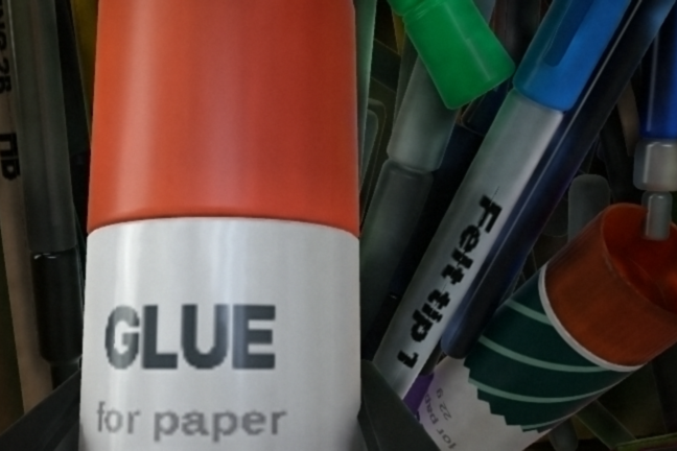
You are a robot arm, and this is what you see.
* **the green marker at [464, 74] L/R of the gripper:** Right
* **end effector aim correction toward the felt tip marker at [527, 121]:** Right 0.05 m and up 0.03 m
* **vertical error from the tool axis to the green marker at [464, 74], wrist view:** Up 0.04 m
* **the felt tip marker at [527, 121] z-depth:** 0.15 m
